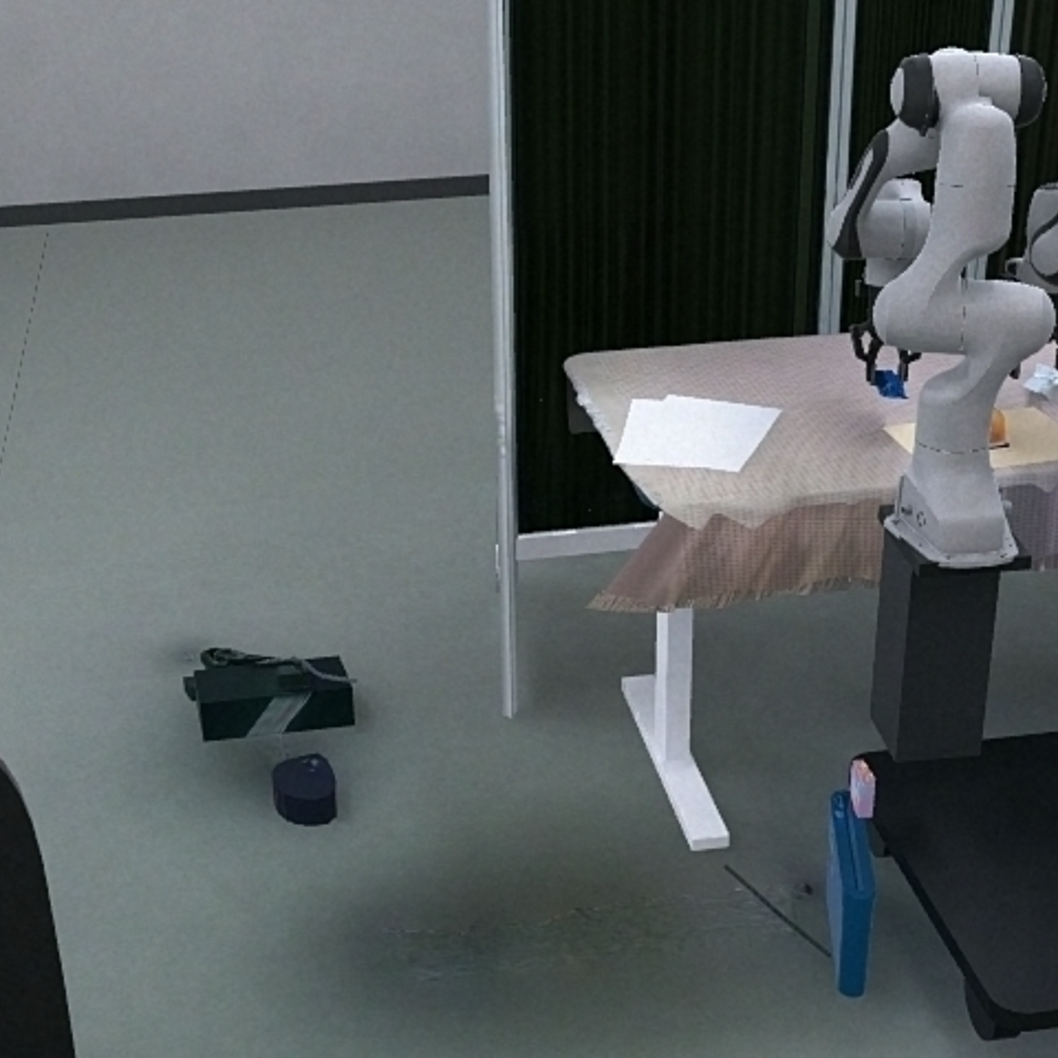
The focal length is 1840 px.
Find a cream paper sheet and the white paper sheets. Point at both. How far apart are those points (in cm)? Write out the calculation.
Cream paper sheet: at (1041, 446), depth ≈ 311.4 cm
White paper sheets: at (688, 433), depth ≈ 320.3 cm
Difference in the image plane ≈ 58.9 cm
Depth difference = 320.3 − 311.4 = 8.9 cm
Distance = √(difference in the image plane² + depth difference²) = √(58.9² + 8.9²) = 59.6 cm
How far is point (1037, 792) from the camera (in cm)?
321.0
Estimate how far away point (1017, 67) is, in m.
2.63
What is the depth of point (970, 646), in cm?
285.4
